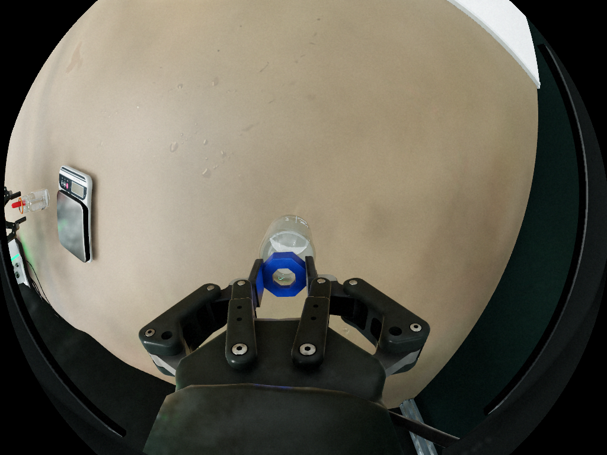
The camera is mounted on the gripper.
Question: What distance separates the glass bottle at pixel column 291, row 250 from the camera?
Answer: 17.7 cm

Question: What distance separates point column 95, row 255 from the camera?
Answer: 31.2 cm

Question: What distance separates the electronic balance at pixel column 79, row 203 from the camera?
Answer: 24.8 cm

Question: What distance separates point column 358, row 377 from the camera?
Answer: 5.9 cm

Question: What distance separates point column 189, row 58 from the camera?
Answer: 22.7 cm

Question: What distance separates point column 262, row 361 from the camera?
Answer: 6.7 cm

